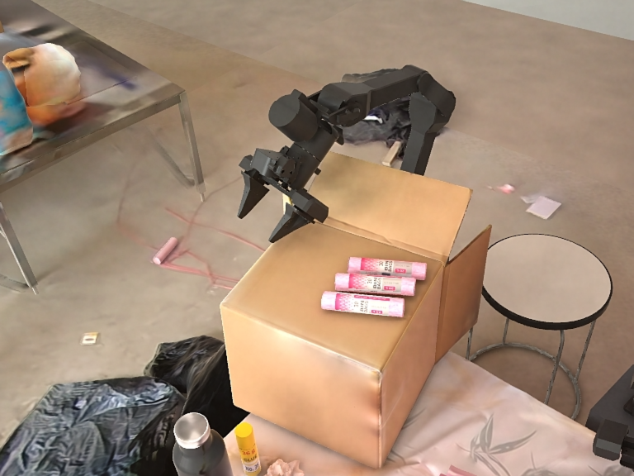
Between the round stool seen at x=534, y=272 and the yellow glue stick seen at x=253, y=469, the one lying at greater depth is the round stool.
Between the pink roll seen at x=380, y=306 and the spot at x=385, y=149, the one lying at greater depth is the spot at x=385, y=149.
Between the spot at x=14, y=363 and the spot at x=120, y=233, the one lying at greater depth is the spot at x=120, y=233.
